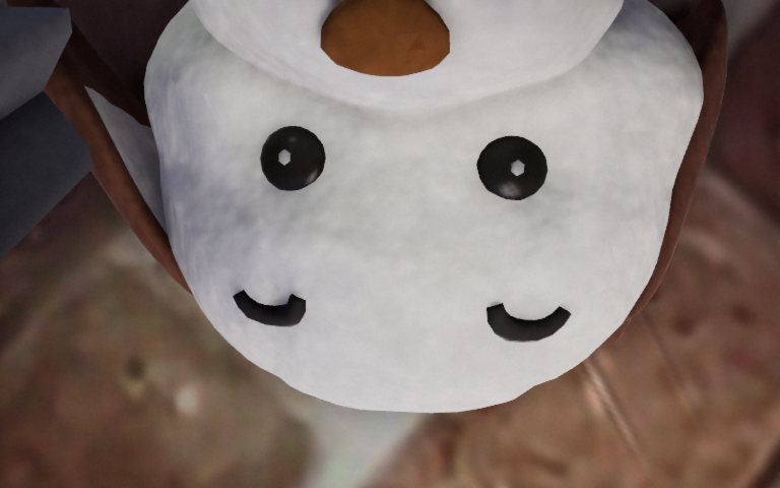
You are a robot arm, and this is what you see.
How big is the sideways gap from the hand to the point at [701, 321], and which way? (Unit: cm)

4.6 right

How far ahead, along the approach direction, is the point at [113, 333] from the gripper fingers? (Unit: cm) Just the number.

1.3

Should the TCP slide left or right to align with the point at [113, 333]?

left

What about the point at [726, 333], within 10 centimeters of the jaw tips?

Yep.

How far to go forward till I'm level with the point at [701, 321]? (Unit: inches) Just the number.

0.6

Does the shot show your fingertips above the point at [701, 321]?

Yep.

